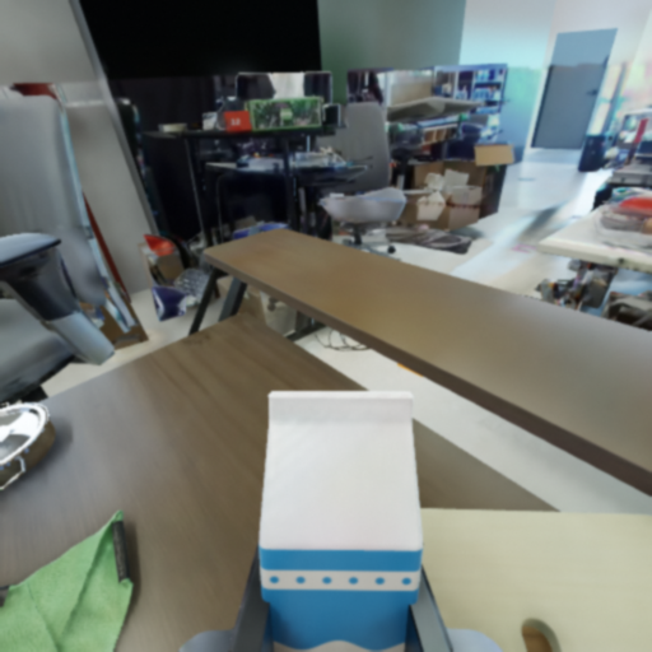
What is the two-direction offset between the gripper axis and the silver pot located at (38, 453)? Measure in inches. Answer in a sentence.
Aligning the claw with the silver pot located at (38, 453) in the tool frame takes 11.8 inches left and 2.8 inches down.
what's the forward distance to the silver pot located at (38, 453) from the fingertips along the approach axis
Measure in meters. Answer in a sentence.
Depth-wise, along the approach, the silver pot located at (38, 453) lies in front of the fingers by 0.233 meters.
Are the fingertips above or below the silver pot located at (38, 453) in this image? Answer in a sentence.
The fingertips appear below the silver pot located at (38, 453) in the image.
